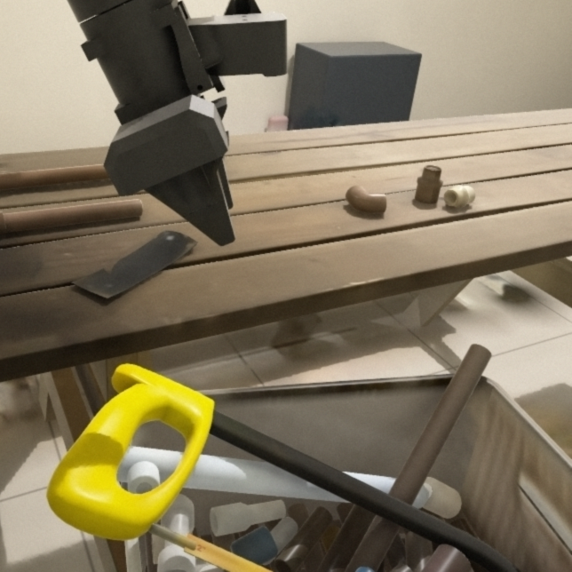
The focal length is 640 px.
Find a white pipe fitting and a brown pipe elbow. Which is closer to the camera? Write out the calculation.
White pipe fitting: at (253, 514), depth ≈ 59.1 cm
Brown pipe elbow: at (361, 196), depth ≈ 81.0 cm
Compare the depths: 59.1 < 81.0
Closer: white pipe fitting
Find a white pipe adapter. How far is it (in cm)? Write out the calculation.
Position in the image: (460, 200)
Edge pixels: (444, 196), (475, 196)
Span in the image = 475 - 444 = 31 px
Physical span ≈ 4.3 cm
Depth = focal length · physical span / span in the image = 640 · 4.3 / 31 = 88.8 cm
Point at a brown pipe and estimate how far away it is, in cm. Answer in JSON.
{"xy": [455, 405], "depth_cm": 57.9}
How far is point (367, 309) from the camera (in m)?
1.906
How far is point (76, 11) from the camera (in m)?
0.362
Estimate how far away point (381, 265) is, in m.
0.700
